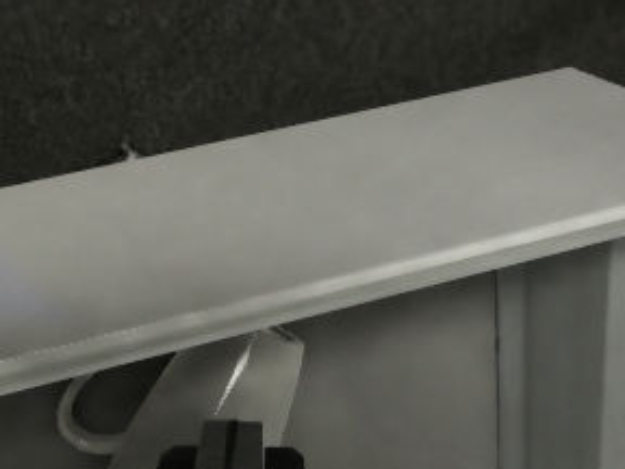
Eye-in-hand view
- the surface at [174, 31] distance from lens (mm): 1109
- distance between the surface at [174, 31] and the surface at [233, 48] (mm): 73
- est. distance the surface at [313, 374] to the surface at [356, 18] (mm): 760
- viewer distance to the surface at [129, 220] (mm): 382
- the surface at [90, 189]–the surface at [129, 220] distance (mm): 45
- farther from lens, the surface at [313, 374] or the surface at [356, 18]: surface at [356, 18]
